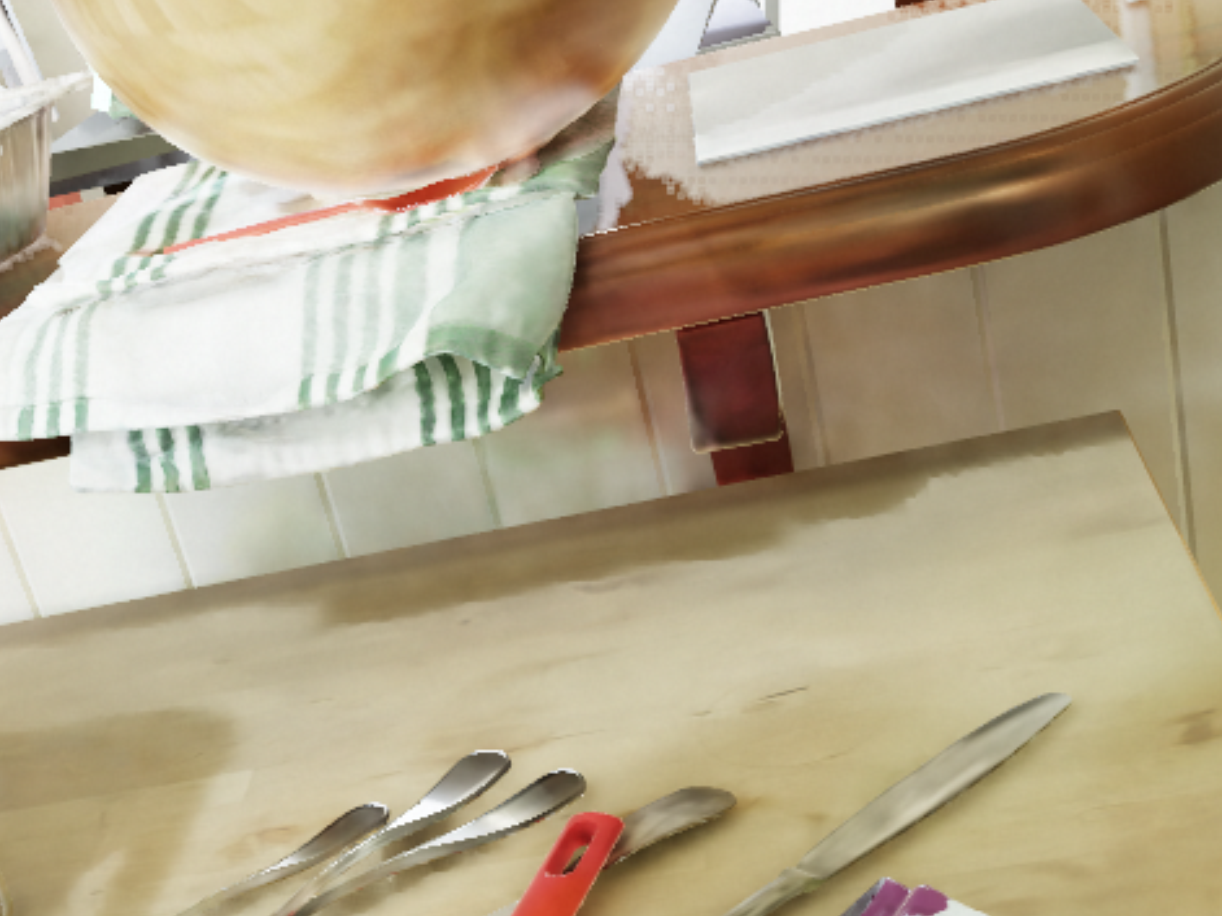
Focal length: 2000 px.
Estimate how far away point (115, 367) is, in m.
0.76
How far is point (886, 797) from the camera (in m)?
0.64
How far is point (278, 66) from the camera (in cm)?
73.2
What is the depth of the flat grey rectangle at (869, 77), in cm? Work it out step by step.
True size ≈ 16.6 cm
Edge pixels: (693, 118), (1102, 23)
Apparent size = √((1102 − 693)² + (118 − 23)²) = 420 px
Depth = focal length × true size / apparent size = 2000 × 16.6 / 420 = 79.0 cm
